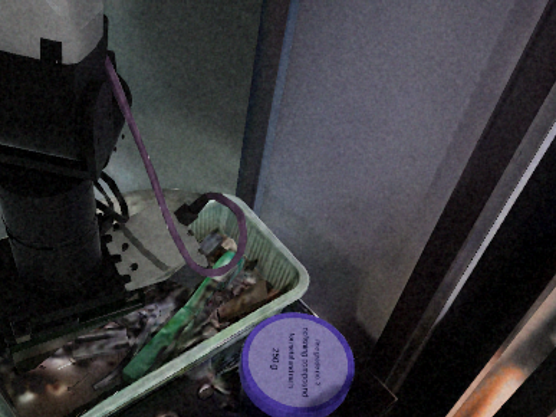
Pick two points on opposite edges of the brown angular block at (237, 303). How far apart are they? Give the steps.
Real size ~ 5.4 cm
Opposite edges: (216, 314), (267, 289)
Size in pixels = sqrt((267 - 216)**2 + (314 - 289)**2) = 57 px
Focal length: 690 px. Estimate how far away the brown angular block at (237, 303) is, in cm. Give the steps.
Depth = focal length * real size / size in pixels = 690 * 5.4 / 57 = 65.4 cm
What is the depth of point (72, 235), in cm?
44.1
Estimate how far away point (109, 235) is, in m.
0.525
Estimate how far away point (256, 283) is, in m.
0.655
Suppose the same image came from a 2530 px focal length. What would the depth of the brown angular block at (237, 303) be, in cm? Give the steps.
Depth = focal length * real size / size in pixels = 2530 * 5.4 / 57 = 239.7 cm
